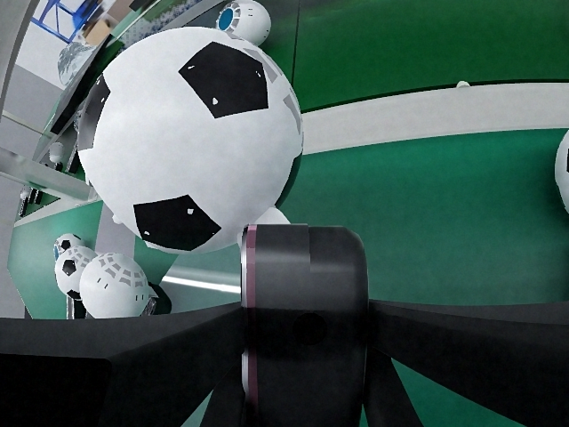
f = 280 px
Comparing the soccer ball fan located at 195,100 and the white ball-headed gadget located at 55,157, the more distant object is the white ball-headed gadget.
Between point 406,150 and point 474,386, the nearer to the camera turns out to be point 474,386.
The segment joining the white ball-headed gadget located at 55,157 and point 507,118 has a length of 102.1 cm.
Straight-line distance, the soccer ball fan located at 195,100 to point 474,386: 5.9 cm.
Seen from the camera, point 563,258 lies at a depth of 10.6 cm.
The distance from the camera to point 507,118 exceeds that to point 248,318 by 9.4 cm.
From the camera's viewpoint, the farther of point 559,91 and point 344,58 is point 344,58.
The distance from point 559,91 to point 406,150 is 14.8 cm.
